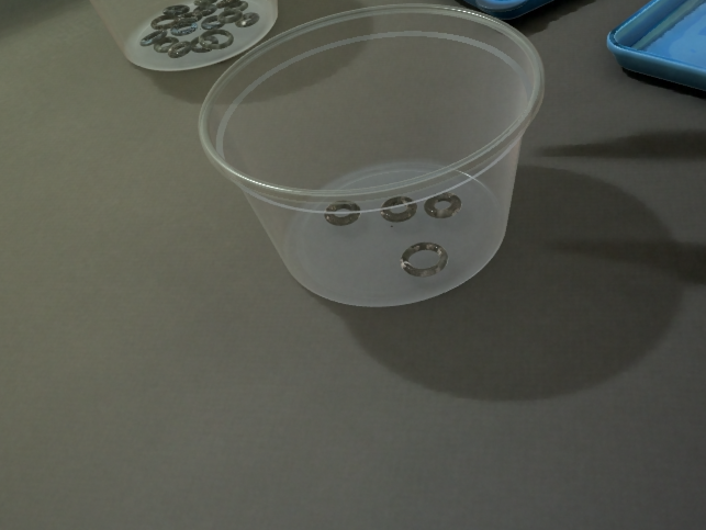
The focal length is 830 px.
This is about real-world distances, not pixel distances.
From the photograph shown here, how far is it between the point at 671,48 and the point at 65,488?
1.032 ft

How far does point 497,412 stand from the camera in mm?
256

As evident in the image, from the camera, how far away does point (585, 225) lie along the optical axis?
310mm

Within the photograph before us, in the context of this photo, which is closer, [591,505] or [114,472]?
[591,505]

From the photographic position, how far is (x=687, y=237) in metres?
0.30

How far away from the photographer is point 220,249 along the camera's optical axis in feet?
1.10

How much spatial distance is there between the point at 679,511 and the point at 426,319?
0.10 metres

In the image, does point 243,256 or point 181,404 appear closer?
point 181,404

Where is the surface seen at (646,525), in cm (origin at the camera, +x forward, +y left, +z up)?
(22.1, -7.8, -6.9)

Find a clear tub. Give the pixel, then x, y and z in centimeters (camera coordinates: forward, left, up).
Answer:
(342, 176), at (35.5, 0.5, 3.8)

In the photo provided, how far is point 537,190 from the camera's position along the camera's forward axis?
33.0 centimetres

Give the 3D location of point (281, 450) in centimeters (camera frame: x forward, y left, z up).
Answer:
(25.9, 2.2, -5.8)

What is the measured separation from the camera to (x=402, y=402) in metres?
0.27

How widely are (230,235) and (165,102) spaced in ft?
0.41

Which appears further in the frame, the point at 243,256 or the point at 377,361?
the point at 243,256

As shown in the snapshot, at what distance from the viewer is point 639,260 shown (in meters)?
0.29

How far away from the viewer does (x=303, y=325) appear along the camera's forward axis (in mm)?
297

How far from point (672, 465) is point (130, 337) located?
7.47 inches
